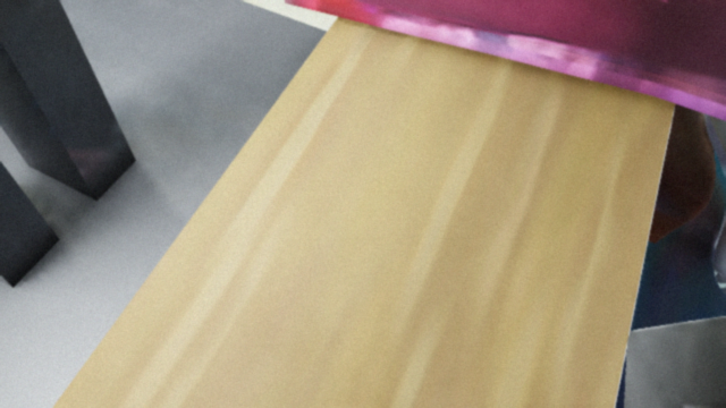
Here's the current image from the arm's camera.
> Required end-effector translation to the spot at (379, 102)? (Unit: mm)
right by 20, up by 54, forward by 289
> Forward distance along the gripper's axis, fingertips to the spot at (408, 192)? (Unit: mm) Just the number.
245
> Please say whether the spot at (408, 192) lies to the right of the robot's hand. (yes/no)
yes
